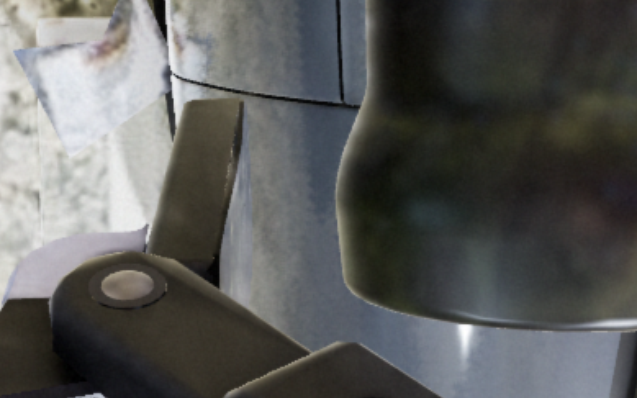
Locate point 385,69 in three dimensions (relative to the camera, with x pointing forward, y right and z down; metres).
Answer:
(0.159, 0.008, -0.015)

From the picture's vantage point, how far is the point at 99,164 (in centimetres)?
60.2

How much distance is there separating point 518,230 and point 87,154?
1.541 ft

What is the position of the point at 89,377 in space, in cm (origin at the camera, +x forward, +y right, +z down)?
(10.7, -1.7, 1.4)

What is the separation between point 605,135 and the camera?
14.6 cm

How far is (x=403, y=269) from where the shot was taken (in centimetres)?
15.3

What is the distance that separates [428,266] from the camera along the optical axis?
15.1cm

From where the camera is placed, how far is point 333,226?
1.376 ft

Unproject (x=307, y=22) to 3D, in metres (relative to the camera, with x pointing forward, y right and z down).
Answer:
(0.409, -0.003, -0.052)

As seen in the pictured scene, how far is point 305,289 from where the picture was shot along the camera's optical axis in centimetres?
43.7

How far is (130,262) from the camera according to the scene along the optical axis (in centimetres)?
11.4

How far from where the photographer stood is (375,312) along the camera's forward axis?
0.417 metres

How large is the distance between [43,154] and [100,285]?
49.3 cm

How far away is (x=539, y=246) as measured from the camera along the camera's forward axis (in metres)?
0.146

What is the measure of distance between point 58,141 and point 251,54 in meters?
0.182

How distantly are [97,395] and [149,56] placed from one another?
0.473 metres

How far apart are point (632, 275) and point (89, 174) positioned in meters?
0.474
